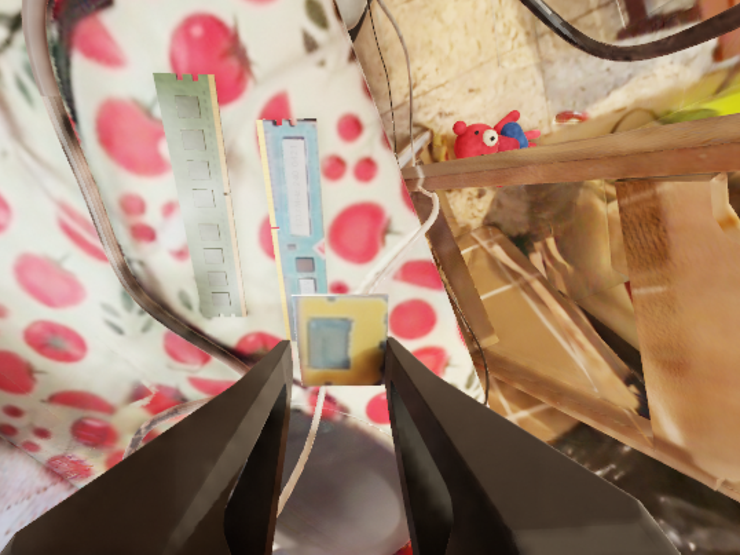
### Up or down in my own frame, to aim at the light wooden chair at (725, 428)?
down

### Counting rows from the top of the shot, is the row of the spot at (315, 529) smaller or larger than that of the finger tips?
larger

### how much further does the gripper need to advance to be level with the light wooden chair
roughly 0.094 m

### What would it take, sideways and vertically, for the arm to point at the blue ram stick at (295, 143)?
left 0.019 m and up 0.062 m

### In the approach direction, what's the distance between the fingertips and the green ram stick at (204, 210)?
roughly 0.081 m

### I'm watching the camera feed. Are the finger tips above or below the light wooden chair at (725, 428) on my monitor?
above

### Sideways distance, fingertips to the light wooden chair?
right 0.360 m

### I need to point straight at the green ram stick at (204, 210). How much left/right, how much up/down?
left 0.070 m and up 0.029 m

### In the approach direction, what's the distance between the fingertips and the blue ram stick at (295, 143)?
roughly 0.080 m

